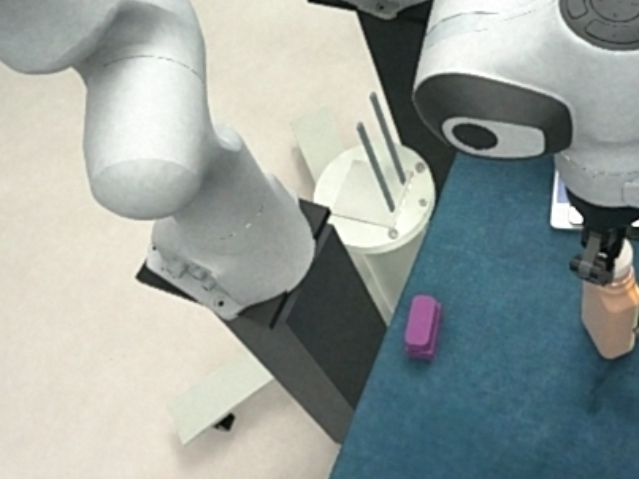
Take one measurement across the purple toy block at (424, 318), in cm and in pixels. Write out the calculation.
Physical size ≈ 7.0 cm
Opposite edges: (417, 358), (429, 296)
Size in the image = √((429 - 417)² + (358 - 296)²) = 63 px
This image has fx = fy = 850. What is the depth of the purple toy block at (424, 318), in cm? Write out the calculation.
Depth = focal length · physical size / size in the image = 850 · 7.0 / 63 = 94.4 cm
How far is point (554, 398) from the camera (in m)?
0.915
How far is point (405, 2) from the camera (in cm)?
125.7
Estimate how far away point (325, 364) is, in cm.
117.5
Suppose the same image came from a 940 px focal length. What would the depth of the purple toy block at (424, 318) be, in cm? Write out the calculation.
Depth = focal length · physical size / size in the image = 940 · 7.0 / 63 = 104.4 cm
